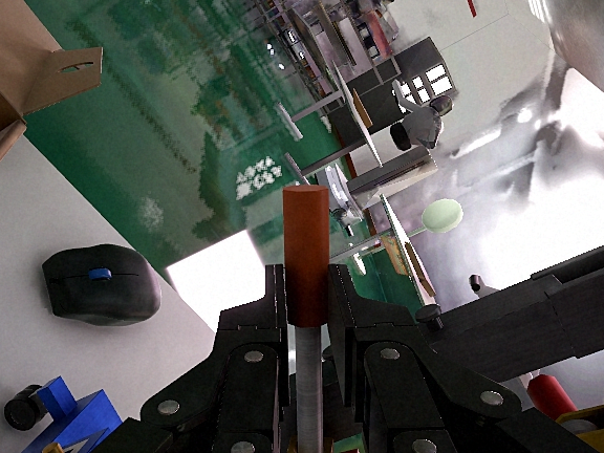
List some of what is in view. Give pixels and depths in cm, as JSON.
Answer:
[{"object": "black computer mouse", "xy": [72, 284], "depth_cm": 34.7}, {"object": "orange-brown handled rod", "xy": [304, 279], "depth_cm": 15.8}]

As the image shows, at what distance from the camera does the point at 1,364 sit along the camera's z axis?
0.968 feet

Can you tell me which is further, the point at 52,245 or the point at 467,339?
the point at 52,245

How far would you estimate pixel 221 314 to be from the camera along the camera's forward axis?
0.13 m

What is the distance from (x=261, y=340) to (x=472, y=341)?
3.12 inches

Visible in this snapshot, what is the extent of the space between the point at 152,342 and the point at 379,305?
0.34 meters

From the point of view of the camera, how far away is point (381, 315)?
132 millimetres

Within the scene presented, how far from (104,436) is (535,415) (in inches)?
7.15

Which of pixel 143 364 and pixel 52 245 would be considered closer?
pixel 52 245

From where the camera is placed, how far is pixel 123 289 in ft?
1.23

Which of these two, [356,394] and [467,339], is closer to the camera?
[356,394]

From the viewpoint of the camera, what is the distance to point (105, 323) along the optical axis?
37.7 cm

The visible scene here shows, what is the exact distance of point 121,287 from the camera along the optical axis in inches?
14.67

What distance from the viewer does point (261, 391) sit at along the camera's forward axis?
4.17 inches

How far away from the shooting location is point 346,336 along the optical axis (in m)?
0.13

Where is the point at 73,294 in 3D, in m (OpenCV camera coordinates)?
(-0.145, 0.043, 0.345)

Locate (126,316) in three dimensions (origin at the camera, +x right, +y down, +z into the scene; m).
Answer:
(-0.121, 0.062, 0.376)

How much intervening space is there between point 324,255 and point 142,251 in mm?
1933
